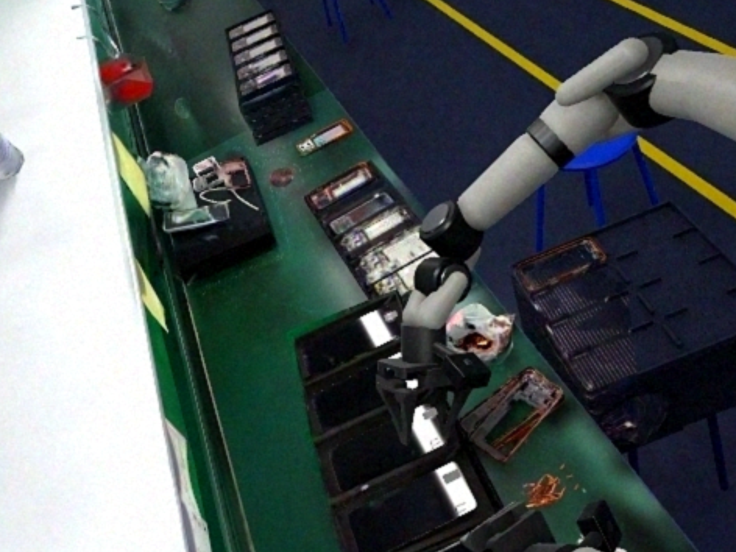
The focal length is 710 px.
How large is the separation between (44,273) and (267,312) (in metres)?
0.615

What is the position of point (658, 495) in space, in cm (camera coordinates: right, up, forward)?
(74.1, -55.8, 181.1)

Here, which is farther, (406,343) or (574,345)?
(574,345)

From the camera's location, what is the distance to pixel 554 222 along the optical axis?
2.593 metres

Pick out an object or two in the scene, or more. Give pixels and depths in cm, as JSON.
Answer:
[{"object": "dark phone", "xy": [367, 396], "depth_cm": 106.7}, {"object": "black tray", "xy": [346, 499], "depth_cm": 95.9}]

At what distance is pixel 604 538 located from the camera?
2.256 ft

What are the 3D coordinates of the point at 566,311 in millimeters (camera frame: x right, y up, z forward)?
(388, -68, 1387)

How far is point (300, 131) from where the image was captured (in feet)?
6.948

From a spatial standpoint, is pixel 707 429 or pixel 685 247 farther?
pixel 707 429

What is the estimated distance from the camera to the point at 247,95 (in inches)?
83.30

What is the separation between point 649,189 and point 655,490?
94.2 centimetres

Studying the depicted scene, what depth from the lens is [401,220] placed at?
1.649 m

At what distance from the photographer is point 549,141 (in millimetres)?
818

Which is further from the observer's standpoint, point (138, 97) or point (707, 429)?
point (138, 97)

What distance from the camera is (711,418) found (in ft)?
5.119

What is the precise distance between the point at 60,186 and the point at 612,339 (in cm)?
102.4

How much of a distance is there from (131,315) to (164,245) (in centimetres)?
101.9

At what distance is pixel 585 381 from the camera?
4.151ft
